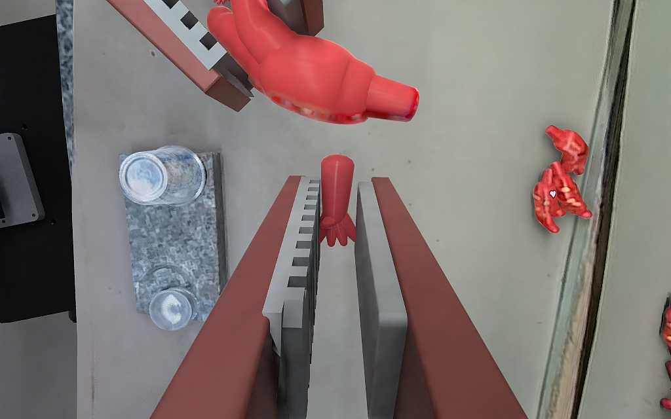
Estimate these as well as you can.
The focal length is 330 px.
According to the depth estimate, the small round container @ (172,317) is 21.2 centimetres from the camera.
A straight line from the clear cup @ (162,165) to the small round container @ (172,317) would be 10.2 centimetres long.
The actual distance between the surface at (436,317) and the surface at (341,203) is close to 4.0 centimetres.
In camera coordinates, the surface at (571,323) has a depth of 23.0 centimetres.
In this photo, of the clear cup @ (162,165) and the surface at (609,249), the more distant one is the surface at (609,249).
